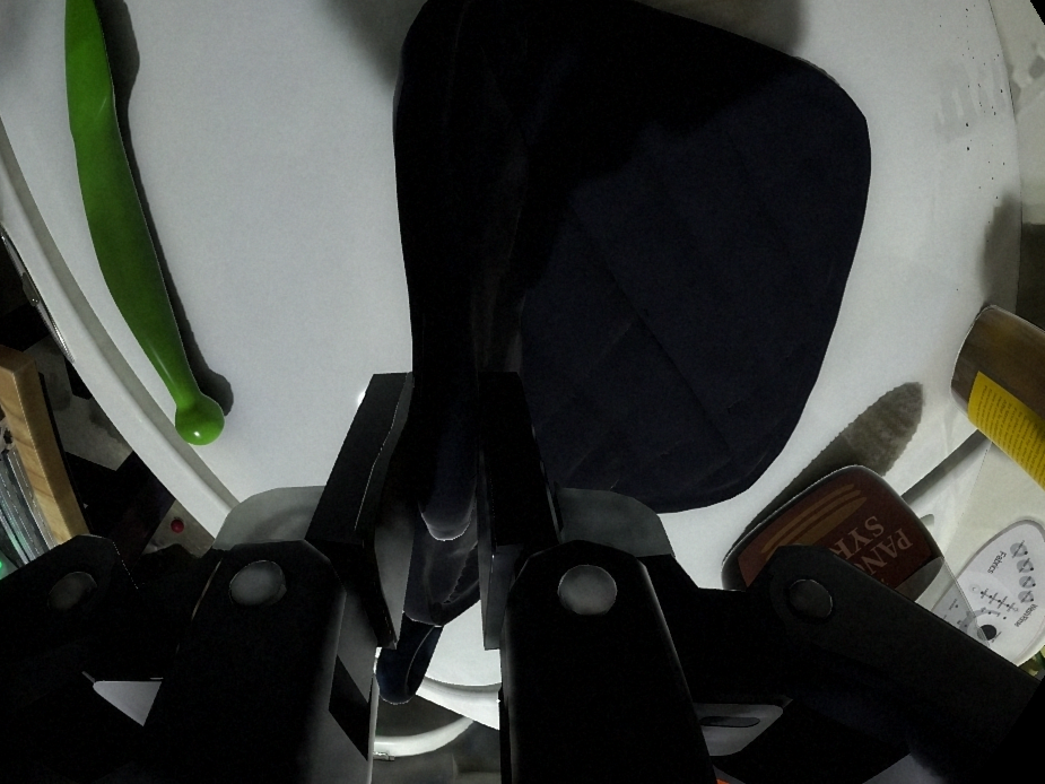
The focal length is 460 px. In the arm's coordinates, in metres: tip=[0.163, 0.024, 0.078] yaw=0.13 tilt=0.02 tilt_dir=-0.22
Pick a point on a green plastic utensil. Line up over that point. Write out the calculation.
Green plastic utensil: pixel (93, 138)
Where the gripper would land: (451, 305)
Offset right in the picture ≈ -0.107 m
Offset up in the picture ≈ 0.061 m
Picture right, in the arm's axes = (cos(yaw), sin(yaw)) = (cos(0.13), sin(0.13)) = (0.992, 0.130)
Picture up, in the arm's axes = (-sin(yaw), cos(yaw)) = (-0.130, 0.992)
Move = offset right × picture right + offset up × picture up = -0.107 × (0.992, 0.130) + 0.061 × (-0.130, 0.992) = (-0.114, 0.047) m
Goal = tip + move = (0.163, 0.024) + (-0.114, 0.047) = (0.049, 0.071) m
Length of the move = √((-0.114)² + 0.047²) = 0.123 m
Lined up to begin with (within 0.02 m)? 0.123 ≥ 0.02, so no
